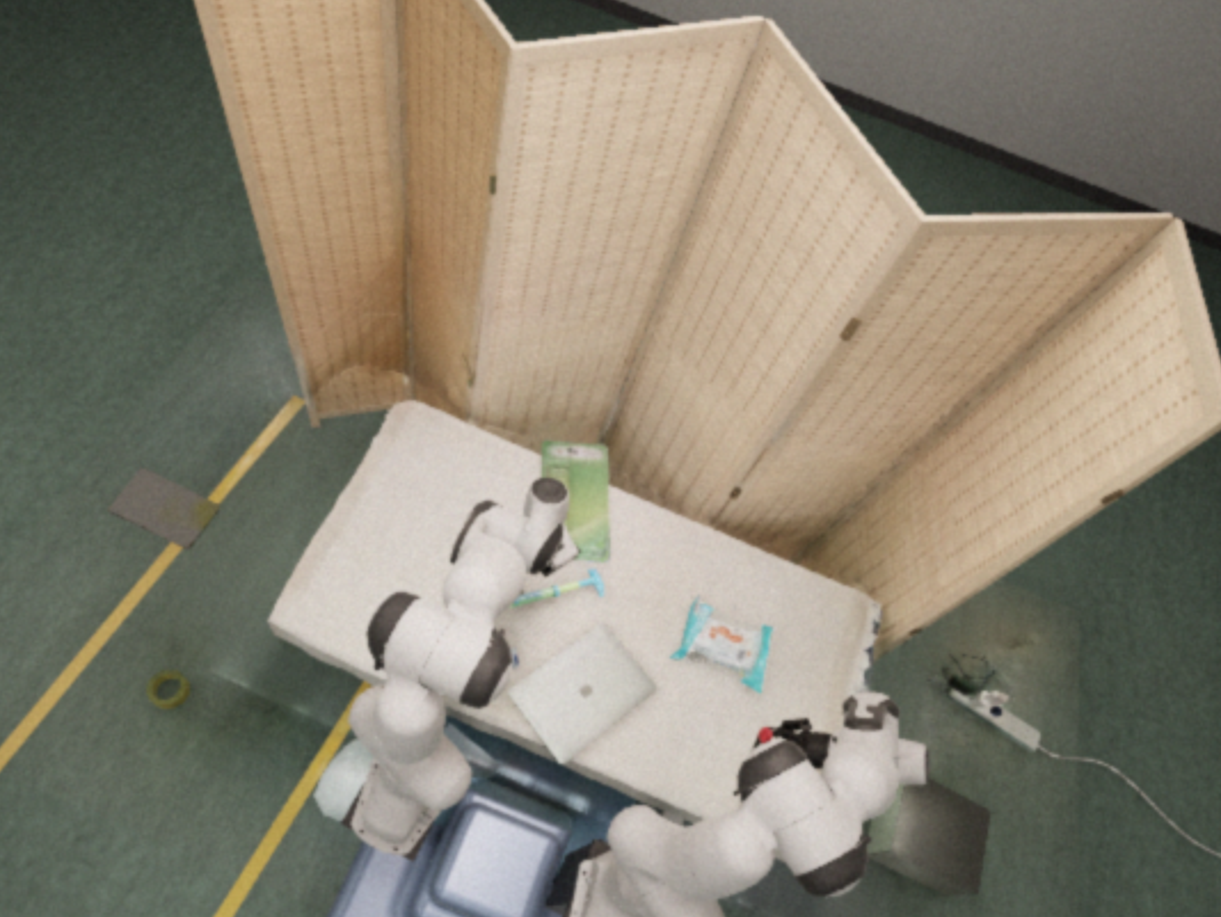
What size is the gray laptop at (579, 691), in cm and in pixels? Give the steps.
Physical size ≈ 30.0 cm
Endpoints: (533, 729), (628, 653)
Size in pixels = √((628 - 533)² + (729 - 653)²) = 122 px
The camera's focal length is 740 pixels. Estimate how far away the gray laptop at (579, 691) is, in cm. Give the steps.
Depth = focal length × physical size / size in pixels = 740 × 30.0 / 122 = 182.0 cm
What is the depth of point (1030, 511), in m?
1.519
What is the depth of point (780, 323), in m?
1.621
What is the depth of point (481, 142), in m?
1.498
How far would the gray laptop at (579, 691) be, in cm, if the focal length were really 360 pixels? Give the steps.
Depth = focal length × physical size / size in pixels = 360 × 30.0 / 122 = 88.5 cm
